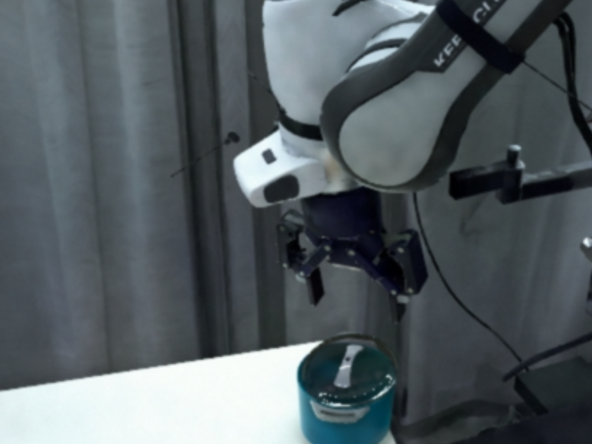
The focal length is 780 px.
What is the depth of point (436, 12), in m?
0.491
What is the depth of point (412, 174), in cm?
53.8
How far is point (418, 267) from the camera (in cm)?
73.2
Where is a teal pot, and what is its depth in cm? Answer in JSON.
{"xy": [351, 427], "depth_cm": 86.3}
